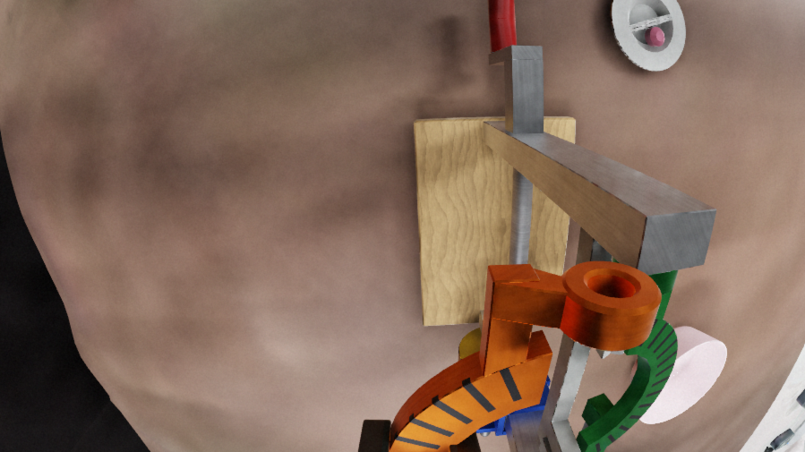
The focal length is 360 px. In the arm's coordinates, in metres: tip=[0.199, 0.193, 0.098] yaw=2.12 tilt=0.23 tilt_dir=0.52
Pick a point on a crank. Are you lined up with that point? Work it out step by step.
Crank: pixel (520, 63)
Going straight down, the gripper lands at: (414, 206)
Error right in the image ≈ 0.050 m
Error up in the image ≈ 0.099 m
Image right, in the arm's axes = (cos(yaw), sin(yaw)) = (cos(2.12), sin(2.12)) = (-0.522, 0.853)
Image up, in the arm's axes = (-sin(yaw), cos(yaw)) = (-0.853, -0.522)
Move = error right × image right + error up × image up = 0.050 × (-0.522, 0.853) + 0.099 × (-0.853, -0.522) = (-0.111, -0.009) m
Target = tip + move = (0.199, 0.193) + (-0.111, -0.009) = (0.088, 0.184) m
Length of the move = √((-0.111)² + (-0.009)²) = 0.111 m
Lined up (within 0.02 m)? 0.111 ≥ 0.02, so no
